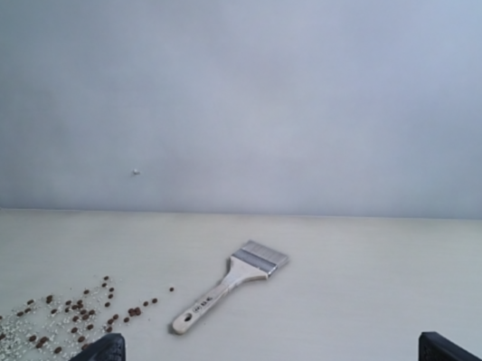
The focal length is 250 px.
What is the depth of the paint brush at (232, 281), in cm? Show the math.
True size: about 22.9 cm
Edges: (173, 332), (272, 247)
Apparent size = sqrt((272 - 173)^2 + (332 - 247)^2) = 130 px
Distance = focal length * true size / apparent size = 250 * 22.9 / 130 = 44.0 cm
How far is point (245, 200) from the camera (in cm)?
66.1
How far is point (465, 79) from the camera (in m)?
0.504
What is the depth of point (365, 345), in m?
0.318
